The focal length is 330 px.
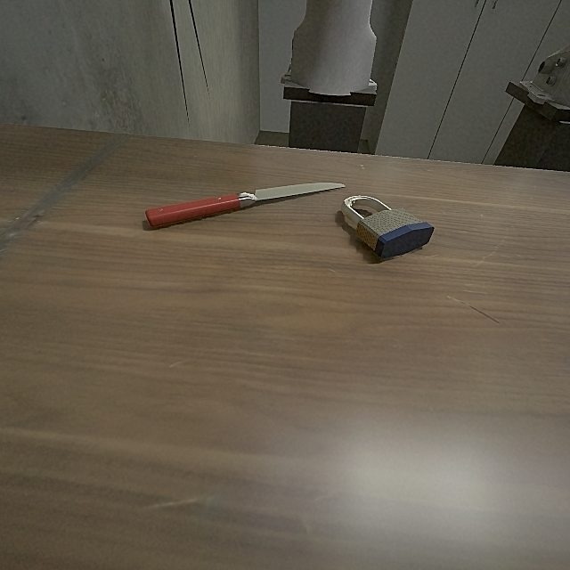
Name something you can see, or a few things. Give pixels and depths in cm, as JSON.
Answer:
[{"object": "knife", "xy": [220, 206], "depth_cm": 30.5}]

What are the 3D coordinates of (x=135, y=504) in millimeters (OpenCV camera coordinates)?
(-66, 97, 143)

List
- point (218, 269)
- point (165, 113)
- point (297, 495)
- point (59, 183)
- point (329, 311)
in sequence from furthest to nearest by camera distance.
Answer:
point (165, 113)
point (59, 183)
point (218, 269)
point (329, 311)
point (297, 495)

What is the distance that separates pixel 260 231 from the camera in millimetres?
297

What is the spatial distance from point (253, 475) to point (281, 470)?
0.045ft

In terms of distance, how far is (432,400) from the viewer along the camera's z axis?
0.19m

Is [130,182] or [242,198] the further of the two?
[130,182]

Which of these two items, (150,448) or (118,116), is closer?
(150,448)

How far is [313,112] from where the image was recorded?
2.010 feet

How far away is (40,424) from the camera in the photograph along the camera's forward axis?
0.17 metres

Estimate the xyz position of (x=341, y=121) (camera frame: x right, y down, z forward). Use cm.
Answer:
(10.8, -31.2, 62.0)

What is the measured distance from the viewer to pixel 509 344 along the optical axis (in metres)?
0.22

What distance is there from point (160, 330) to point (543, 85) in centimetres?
87.8

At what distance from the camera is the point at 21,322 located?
209mm

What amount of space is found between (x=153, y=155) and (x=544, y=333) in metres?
0.43

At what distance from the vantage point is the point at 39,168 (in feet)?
1.18

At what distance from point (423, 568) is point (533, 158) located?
79.0 cm

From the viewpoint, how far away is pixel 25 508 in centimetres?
14.0
